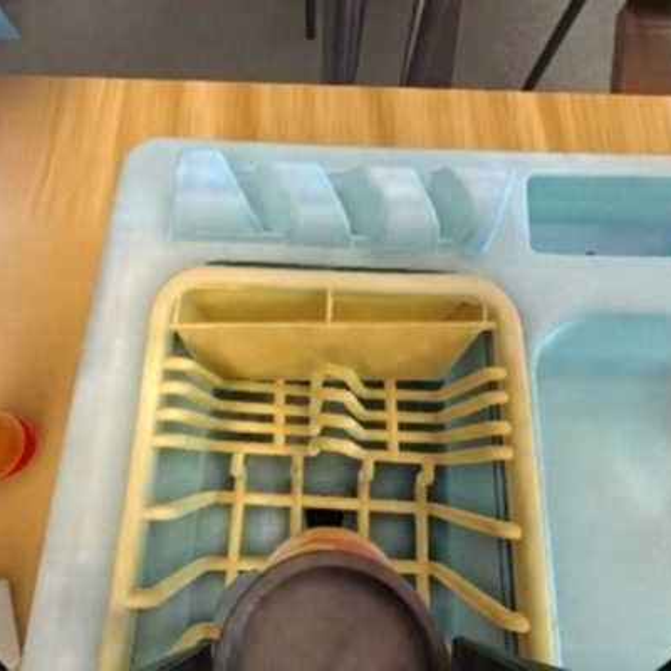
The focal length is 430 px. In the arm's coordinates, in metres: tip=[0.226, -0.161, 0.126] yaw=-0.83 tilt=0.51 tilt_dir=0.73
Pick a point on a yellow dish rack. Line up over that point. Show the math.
Yellow dish rack: pixel (291, 327)
Where the gripper would land: (328, 608)
Gap right in the picture ≈ -0.011 m
Gap up in the picture ≈ 0.102 m
Picture right, in the arm's axes = (cos(yaw), sin(yaw)) = (cos(-0.83), sin(-0.83)) = (0.675, -0.738)
Picture up, in the arm's axes = (-sin(yaw), cos(yaw)) = (0.738, 0.675)
Move = gap right * picture right + gap up * picture up = -0.011 * (0.675, -0.738) + 0.102 * (0.738, 0.675) = (0.068, 0.077) m
Goal = tip + move = (0.226, -0.161) + (0.068, 0.077) = (0.294, -0.084) m
Distance to move = sqrt(0.068^2 + 0.077^2) = 0.103 m
Already lined up (within 0.02 m)? 0.103 >= 0.02, so no
